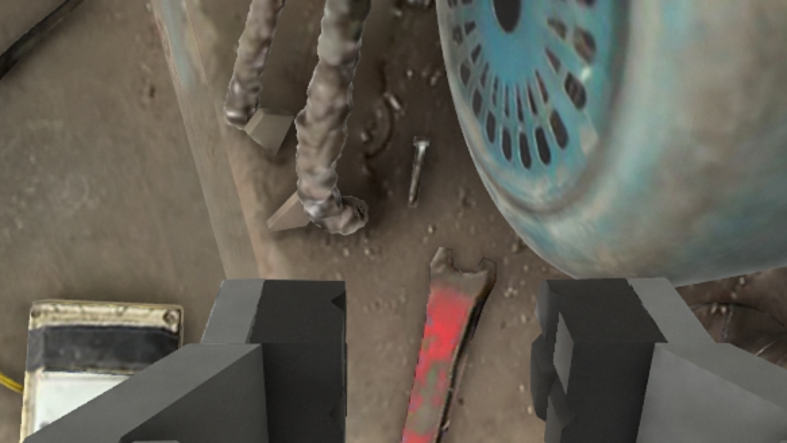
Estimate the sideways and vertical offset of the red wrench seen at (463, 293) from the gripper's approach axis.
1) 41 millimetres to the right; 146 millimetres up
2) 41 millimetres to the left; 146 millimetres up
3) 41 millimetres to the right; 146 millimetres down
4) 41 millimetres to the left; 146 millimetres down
3)
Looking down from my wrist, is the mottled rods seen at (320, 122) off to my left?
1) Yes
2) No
1)
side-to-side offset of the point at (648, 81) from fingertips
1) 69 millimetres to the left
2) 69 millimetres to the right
2)
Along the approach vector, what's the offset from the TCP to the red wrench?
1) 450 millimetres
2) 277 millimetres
2)
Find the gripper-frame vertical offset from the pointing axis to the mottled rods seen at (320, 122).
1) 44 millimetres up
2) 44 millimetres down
2)
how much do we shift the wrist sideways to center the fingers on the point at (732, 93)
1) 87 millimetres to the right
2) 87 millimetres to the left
1)
